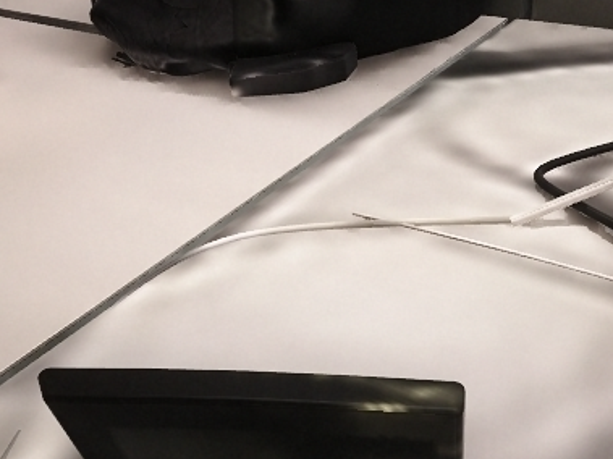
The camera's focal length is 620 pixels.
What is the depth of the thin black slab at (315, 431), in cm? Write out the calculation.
Physical size ~ 12.0 cm
Endpoints: (56, 420), (463, 438)
Size in the image = sqrt((463 - 56)**2 + (438 - 420)**2) = 407 px
Distance = focal length * physical size / size in the image = 620 * 12.0 / 407 = 18.3 cm
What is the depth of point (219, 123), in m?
0.421
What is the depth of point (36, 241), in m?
0.325
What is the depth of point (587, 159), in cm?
34.8
